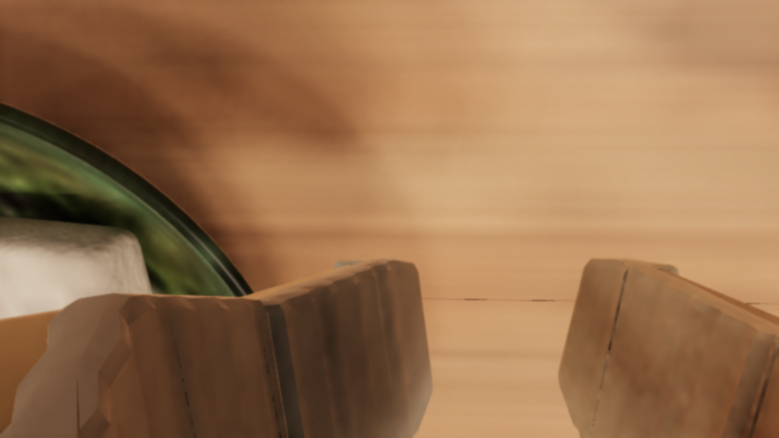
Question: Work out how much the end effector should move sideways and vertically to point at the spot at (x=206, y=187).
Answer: Shift it 0.07 m to the left and 0.01 m up.

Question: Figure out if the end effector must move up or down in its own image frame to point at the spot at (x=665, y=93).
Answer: Should be up.

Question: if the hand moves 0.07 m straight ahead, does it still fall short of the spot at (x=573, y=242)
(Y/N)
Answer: Y.

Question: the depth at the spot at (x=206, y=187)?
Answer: It's roughly 0.22 m from the lens.

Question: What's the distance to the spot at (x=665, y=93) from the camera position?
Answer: I'd estimate 0.20 m.

